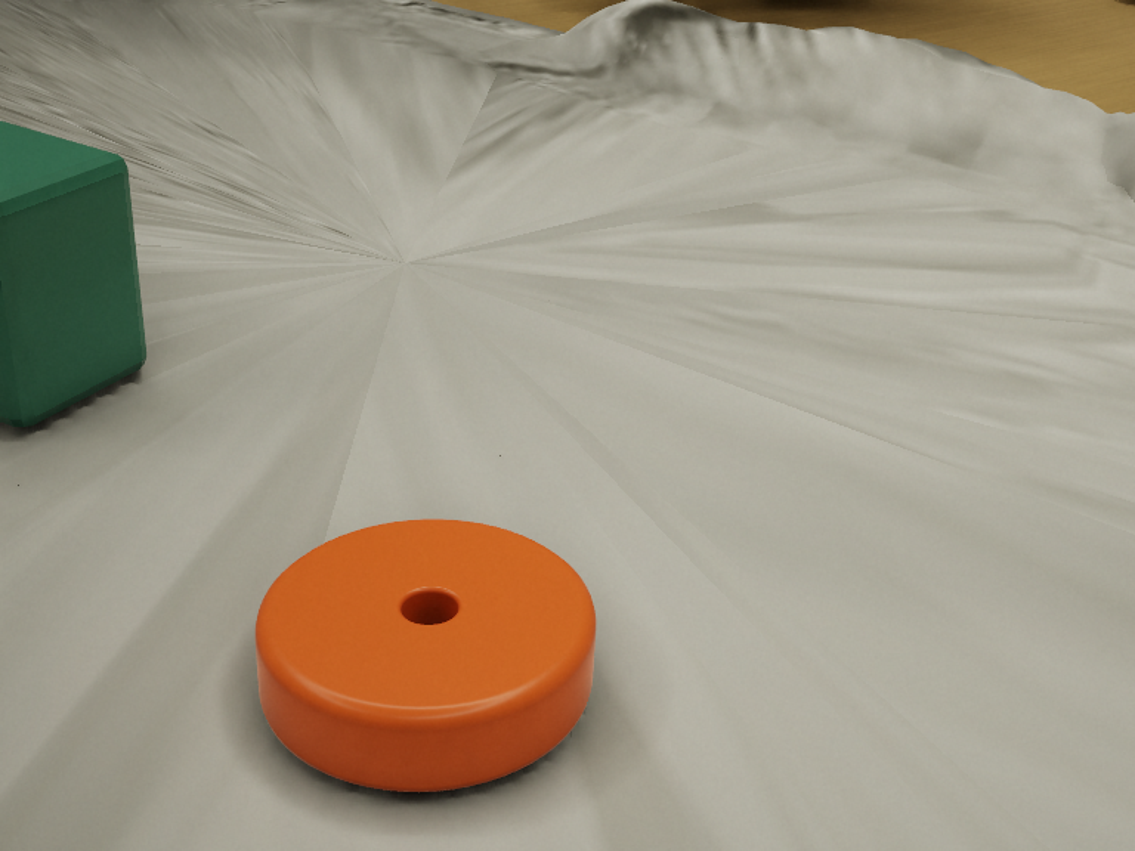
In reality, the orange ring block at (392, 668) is 3.4 centimeters wide.
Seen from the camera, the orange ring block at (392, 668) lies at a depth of 14.9 centimeters.
